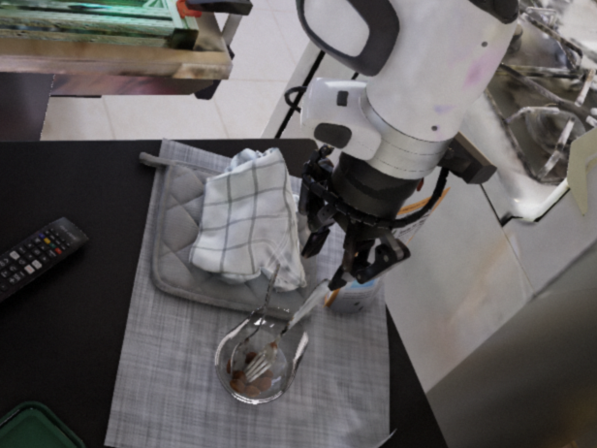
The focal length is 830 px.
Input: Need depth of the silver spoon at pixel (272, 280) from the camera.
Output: about 0.869 m
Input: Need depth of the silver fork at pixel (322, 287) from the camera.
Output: about 0.886 m
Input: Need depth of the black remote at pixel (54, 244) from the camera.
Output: about 0.948 m
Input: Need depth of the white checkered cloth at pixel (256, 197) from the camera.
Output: about 1.029 m
